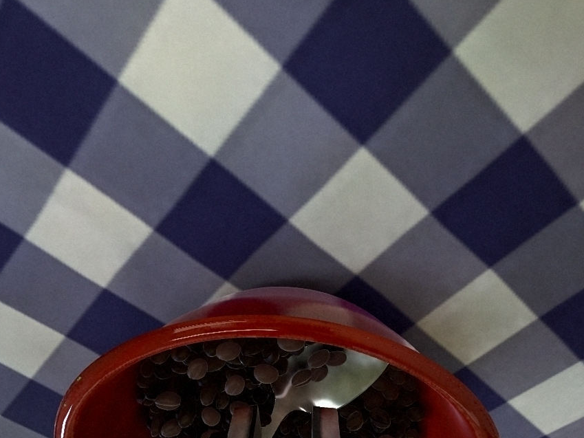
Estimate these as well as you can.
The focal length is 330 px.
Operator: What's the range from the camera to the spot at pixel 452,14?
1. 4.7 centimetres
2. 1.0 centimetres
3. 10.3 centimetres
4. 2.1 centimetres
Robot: 3
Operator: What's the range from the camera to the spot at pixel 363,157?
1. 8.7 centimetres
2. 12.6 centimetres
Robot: 2
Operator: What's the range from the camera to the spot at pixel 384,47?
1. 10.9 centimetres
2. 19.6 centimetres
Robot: 1
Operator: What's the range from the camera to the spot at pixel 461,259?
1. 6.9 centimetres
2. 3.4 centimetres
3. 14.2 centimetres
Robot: 3
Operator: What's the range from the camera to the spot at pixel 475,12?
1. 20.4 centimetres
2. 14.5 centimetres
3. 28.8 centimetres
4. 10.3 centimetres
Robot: 4
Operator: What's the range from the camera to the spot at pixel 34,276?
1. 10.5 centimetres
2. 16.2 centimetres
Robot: 2
